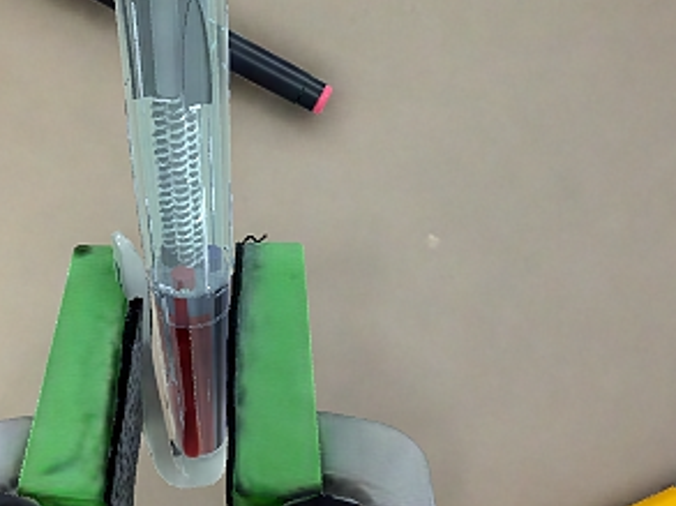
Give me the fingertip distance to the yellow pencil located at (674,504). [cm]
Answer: about 18.3 centimeters
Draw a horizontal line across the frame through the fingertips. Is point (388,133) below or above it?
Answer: above
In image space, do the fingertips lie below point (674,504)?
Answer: no
